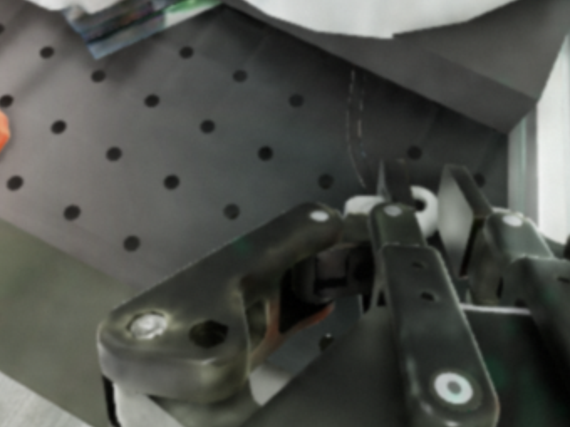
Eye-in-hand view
1. Pixel <25, 211> and pixel <448, 332>: which is further from the camera?
Comparing pixel <25, 211> with pixel <448, 332>, the object at greater depth is pixel <25, 211>.
2. What's the distance from my viewpoint to pixel <240, 138>?
Pixel <240, 138> lies at roughly 177 millimetres from the camera.
3. Measure the straight-line distance from pixel <238, 322> to pixel <25, 211>.
The distance from pixel <238, 322> to pixel <25, 211> is 131 millimetres.
4. Pixel <347, 324> or pixel <238, 322>: which one is farther away from the camera?
Of pixel <347, 324> and pixel <238, 322>, the more distant from the viewpoint is pixel <347, 324>.
